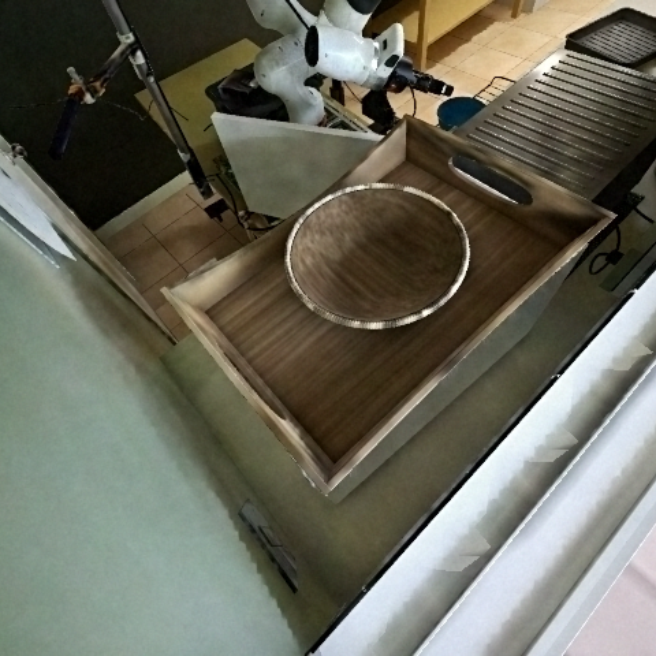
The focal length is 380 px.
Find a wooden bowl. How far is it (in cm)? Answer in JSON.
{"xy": [356, 242], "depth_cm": 59.6}
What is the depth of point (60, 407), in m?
0.30
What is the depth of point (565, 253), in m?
0.49
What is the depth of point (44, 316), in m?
0.42
